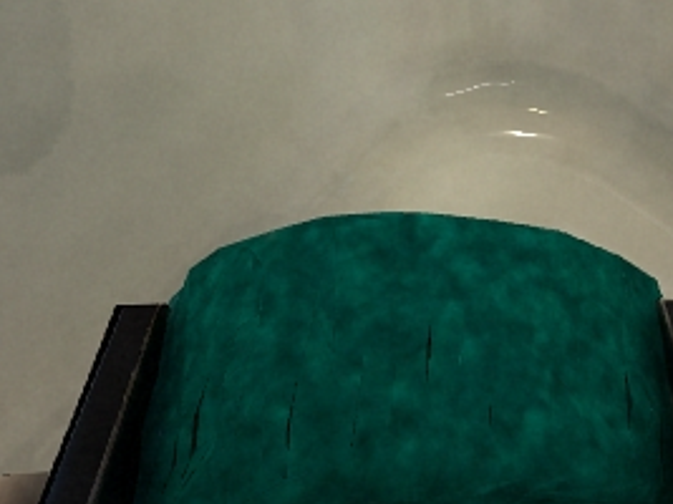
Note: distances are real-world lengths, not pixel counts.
Question: What is the distance between the point at (404, 223) and the point at (495, 429), measured point to point?
Answer: Close to 3.0 cm.

Question: What is the distance between the point at (134, 444) and the point at (606, 349), measured point to point?
Answer: Close to 6.6 cm.

Question: What is the distance between the point at (538, 442) and the green scrubber @ (470, 419), measured point to point?
Answer: Close to 0.9 cm.

Question: What is the distance between the point at (137, 374) and the point at (414, 404), measured point to point?
Answer: Close to 4.3 cm.

Question: Need depth of the green scrubber @ (470, 419) from the camera.
Answer: I'd estimate 9.4 cm.

Question: Can you tell how far the point at (606, 349) is from the camera?
Answer: About 10.4 cm from the camera.

